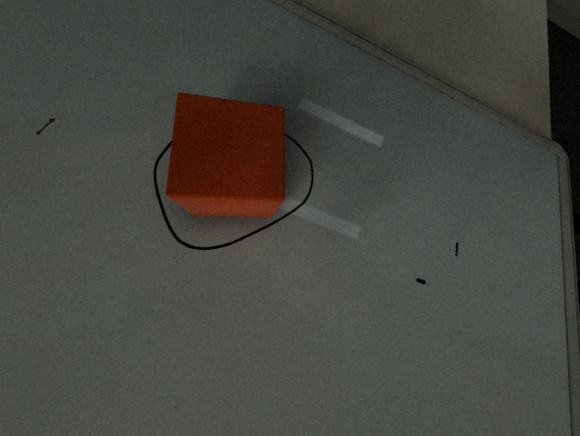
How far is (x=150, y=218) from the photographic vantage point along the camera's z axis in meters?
0.131

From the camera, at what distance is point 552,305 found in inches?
7.11

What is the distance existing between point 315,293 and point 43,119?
200 millimetres

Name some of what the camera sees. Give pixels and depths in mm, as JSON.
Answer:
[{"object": "orange cube", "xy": [215, 169], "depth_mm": 91}]

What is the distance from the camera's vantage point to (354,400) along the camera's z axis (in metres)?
0.137

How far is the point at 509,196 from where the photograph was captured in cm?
19.3

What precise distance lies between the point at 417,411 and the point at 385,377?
0.031 metres

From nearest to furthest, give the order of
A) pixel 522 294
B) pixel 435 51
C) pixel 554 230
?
1. pixel 522 294
2. pixel 554 230
3. pixel 435 51

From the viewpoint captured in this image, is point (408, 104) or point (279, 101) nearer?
point (279, 101)

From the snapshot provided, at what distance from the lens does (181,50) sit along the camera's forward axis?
15.2cm

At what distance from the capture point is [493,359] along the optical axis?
0.527 ft

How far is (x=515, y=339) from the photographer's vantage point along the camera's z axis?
167mm

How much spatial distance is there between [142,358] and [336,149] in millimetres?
181

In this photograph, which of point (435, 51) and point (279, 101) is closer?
point (279, 101)

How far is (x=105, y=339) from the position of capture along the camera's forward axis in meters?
0.118

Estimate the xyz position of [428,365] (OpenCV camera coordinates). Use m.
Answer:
(0.098, 0.103, 0.150)

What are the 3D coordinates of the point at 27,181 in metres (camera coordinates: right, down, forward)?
(-0.148, -0.022, 0.122)

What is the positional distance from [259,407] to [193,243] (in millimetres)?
102
